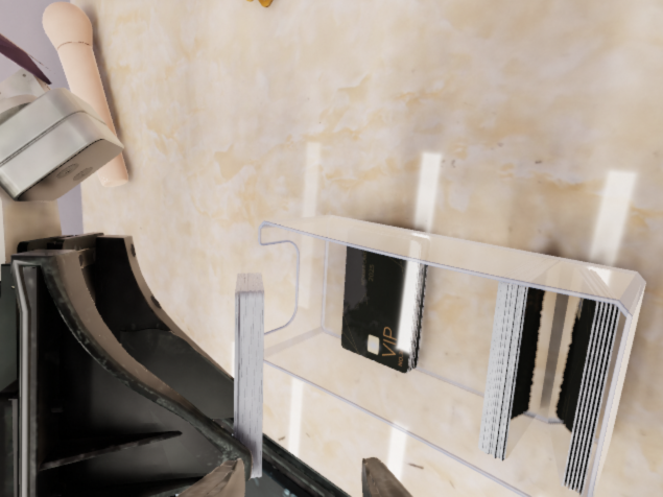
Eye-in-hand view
the black card near 559,416 lateral side vs the fingertips: Right.
the spot at 40,301 from gripper fingertips: 10.3 centimetres.
vertical error from the gripper axis to the spot at 39,183, wrist view: Up by 4.5 centimetres.
the black card near 559,416 range from camera: 20.9 centimetres.
gripper advance to level with the spot at 39,183: 8.0 centimetres.
